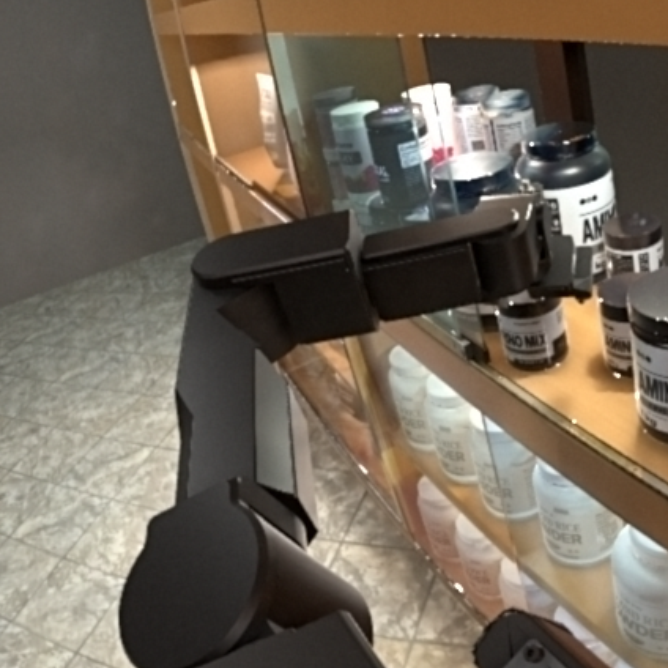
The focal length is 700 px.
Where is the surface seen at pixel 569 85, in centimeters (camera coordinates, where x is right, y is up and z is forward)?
(43.1, 45.3, 117.9)

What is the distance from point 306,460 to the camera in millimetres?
532

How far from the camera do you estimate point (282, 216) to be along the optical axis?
1.782m

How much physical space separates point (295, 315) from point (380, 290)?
8.4 cm

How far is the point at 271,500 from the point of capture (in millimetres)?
454

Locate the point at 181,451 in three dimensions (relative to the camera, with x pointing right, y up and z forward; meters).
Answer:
(-0.116, -0.091, 0.524)

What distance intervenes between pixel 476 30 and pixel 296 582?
20.74 inches

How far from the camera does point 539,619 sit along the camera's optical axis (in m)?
0.249

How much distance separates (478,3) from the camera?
1.995ft

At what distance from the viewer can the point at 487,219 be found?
24.86 inches

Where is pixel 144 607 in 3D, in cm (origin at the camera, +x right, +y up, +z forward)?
(-11.7, -16.5, 39.3)

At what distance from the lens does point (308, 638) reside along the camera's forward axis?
0.328 meters

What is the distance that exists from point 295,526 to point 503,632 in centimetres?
22.5

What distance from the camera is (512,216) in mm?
622

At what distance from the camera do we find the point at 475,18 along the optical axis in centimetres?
62.4

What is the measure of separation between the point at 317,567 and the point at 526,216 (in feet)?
1.276

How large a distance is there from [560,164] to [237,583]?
0.834 meters
